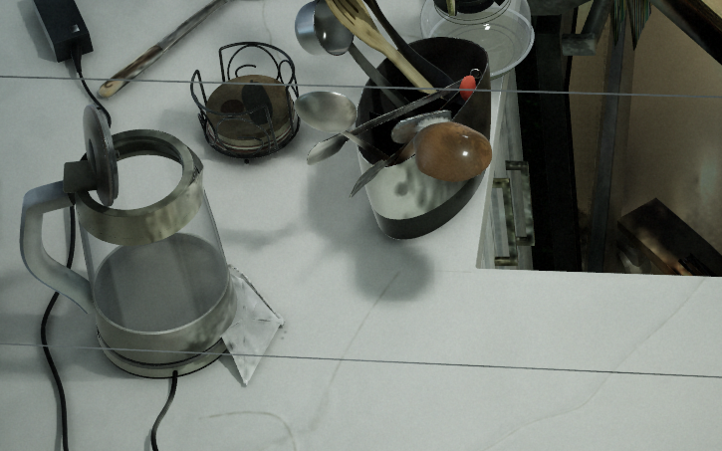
the wooden utensil at (348, 13) z distance from camera = 3.01 m
estimated 3D distance, the black power adapter at (65, 22) to the wooden utensil at (348, 13) = 0.48 m
the tall glass kettle at (138, 185) z distance from camera = 2.98 m
which farther the black power adapter at (65, 22) vs the brown ladle at (436, 145) = the black power adapter
